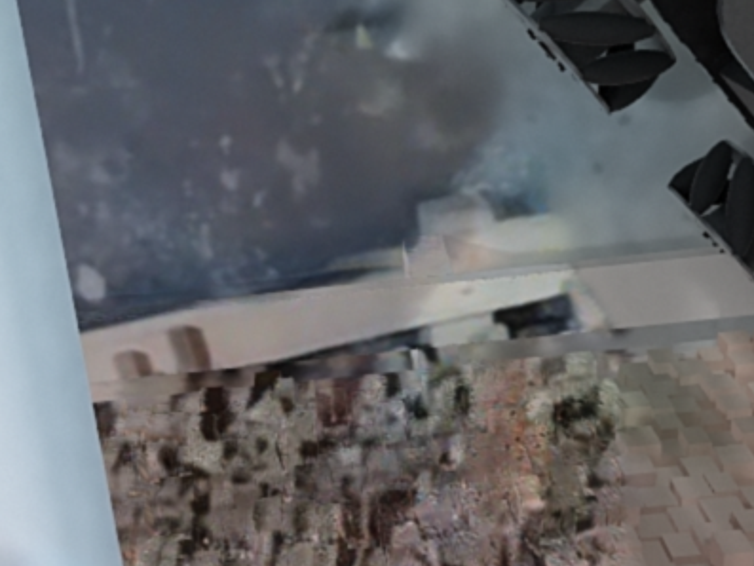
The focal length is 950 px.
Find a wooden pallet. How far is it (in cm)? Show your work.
Position in the image: (213, 329)
Endpoints: (410, 237), (437, 373)
Apparent span = √((437 - 410)² + (373 - 237)²) = 139 px
Physical span ≈ 15.9 cm
Distance = focal length × physical span / apparent span = 950 × 15.9 / 139 = 108.7 cm
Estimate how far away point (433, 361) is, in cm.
104.8
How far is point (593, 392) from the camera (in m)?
0.952
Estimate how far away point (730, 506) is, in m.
0.803
